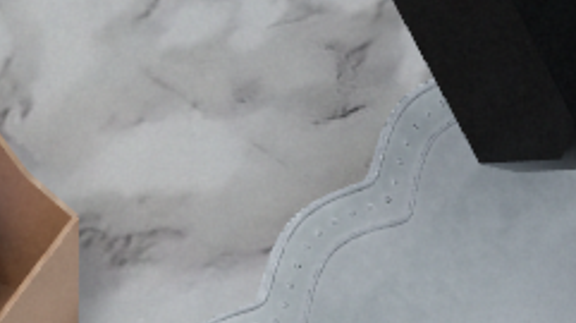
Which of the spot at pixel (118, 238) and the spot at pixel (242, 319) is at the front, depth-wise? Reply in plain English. The nearer one is the spot at pixel (242, 319).
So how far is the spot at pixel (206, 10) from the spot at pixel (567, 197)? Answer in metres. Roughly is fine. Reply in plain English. approx 0.38 m
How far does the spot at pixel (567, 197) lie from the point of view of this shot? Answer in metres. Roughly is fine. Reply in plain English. About 0.51 m.
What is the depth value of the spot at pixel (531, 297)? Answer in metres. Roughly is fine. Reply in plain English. Estimated at 0.49 m.
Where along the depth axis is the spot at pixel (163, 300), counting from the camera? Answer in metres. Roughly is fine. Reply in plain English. 0.80 m.
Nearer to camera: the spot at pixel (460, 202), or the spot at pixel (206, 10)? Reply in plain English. It looks like the spot at pixel (460, 202) is nearer.
